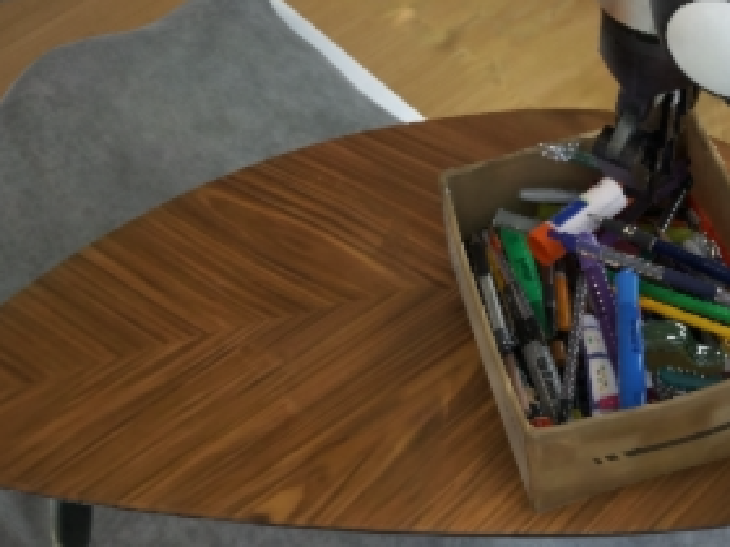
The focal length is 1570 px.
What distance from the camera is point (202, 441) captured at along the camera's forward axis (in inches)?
45.03

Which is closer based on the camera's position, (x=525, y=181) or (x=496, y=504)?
(x=496, y=504)

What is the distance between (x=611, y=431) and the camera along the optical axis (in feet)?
3.285

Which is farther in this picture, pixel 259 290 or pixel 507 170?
pixel 259 290

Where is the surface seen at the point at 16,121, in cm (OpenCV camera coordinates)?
(-42.9, -19.0, 198.1)

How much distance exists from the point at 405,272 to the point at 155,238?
20.5 centimetres

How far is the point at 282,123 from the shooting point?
196.5cm

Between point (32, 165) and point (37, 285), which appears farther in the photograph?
point (32, 165)

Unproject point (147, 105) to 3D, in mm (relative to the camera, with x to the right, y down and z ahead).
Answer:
(-272, -211, 1994)

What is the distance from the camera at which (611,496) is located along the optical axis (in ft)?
3.531

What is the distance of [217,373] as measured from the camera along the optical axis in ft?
3.863

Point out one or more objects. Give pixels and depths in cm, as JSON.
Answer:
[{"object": "ballpoint pen", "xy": [723, 269], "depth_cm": 107.1}]

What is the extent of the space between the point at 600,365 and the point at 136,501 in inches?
13.24

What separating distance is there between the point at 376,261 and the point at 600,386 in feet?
0.758

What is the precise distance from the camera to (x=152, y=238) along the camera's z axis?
4.147 feet

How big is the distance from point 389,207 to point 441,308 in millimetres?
110

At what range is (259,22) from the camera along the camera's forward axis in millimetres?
2099

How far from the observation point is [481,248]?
1145mm
